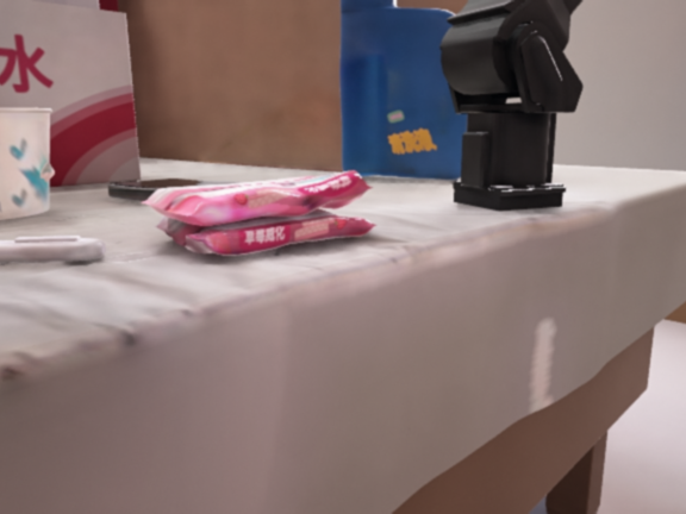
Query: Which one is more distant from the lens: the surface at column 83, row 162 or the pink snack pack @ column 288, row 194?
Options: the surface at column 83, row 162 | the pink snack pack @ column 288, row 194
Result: the surface at column 83, row 162
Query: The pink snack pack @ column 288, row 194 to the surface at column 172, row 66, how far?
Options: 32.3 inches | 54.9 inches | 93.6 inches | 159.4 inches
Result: 32.3 inches
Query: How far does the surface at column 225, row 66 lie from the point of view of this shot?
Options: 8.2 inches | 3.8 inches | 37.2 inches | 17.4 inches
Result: 37.2 inches
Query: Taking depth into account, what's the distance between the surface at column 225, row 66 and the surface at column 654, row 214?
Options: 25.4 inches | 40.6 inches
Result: 25.4 inches
